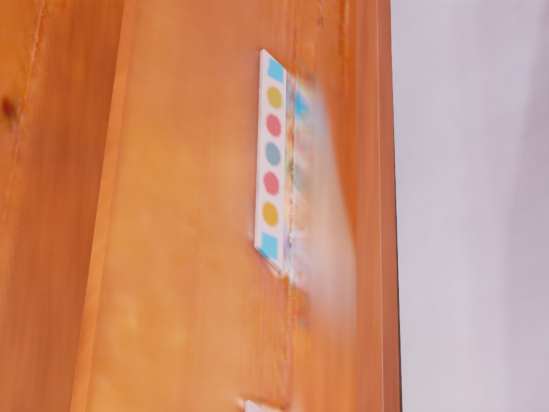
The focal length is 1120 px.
- shallower of the thin multicoloured box at [268, 156] and point [28, 107]: thin multicoloured box at [268, 156]
- shallower of point [33, 299] and point [281, 156]: point [281, 156]
- distance camera to point [44, 189] (m): 1.28
- true distance the thin multicoloured box at [268, 156] to point [26, 89] (m): 0.49
- distance camera to point [33, 26] (m): 1.37
- sensor-to-point [26, 89] distance (m): 1.32
